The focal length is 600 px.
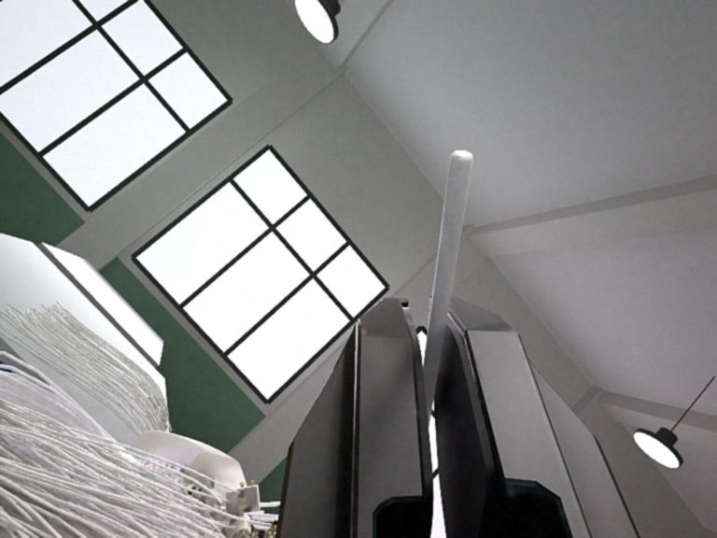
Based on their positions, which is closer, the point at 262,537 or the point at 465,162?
the point at 465,162

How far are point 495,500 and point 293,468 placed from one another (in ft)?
0.075

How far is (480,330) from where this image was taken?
8.0 centimetres

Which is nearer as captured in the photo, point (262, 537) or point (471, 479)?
point (471, 479)

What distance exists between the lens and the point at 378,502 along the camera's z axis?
57 millimetres

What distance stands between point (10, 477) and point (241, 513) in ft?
0.924

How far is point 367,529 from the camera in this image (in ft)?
0.179

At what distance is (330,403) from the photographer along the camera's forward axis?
3.05 inches

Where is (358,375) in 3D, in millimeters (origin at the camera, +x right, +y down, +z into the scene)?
(0, 13, 73)

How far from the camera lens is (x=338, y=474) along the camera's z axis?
0.068 metres

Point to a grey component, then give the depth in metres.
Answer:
(442,282), 0.077 metres

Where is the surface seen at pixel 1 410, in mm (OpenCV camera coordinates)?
(-421, 167, 703)

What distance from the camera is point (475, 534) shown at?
2.53 inches

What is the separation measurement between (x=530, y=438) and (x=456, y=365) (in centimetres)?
1.8

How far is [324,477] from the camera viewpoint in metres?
0.067

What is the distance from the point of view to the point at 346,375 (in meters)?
0.081

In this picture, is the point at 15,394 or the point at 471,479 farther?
the point at 15,394

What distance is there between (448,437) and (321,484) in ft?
0.080
